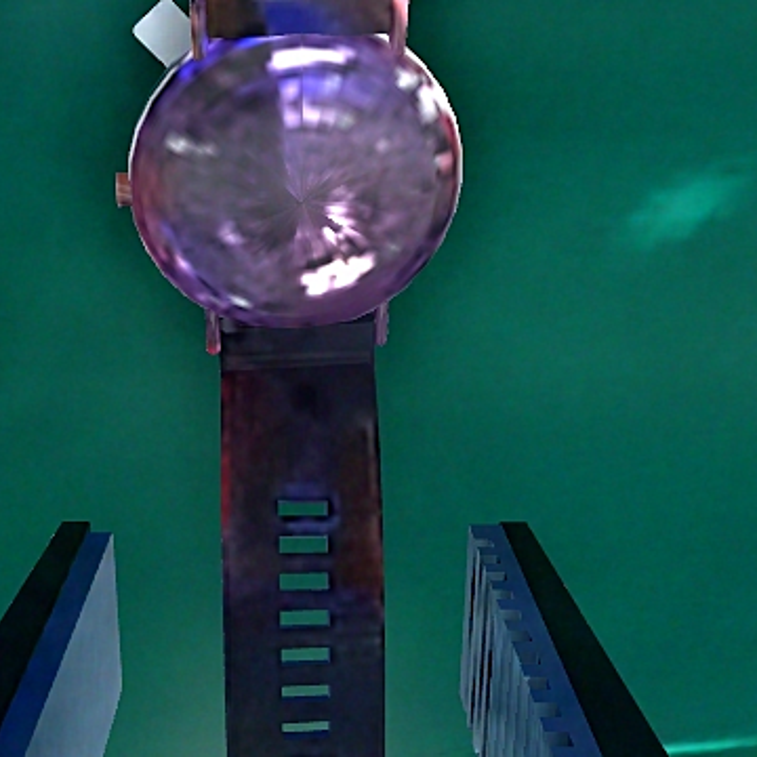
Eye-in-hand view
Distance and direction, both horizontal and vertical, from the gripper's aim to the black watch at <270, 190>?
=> 3 millimeters left / 50 millimeters up
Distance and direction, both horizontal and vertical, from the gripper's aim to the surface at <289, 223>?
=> 1 millimeter left / 46 millimeters up
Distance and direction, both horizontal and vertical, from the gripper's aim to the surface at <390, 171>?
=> 12 millimeters right / 52 millimeters up
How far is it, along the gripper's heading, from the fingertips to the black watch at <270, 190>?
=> 19 millimeters
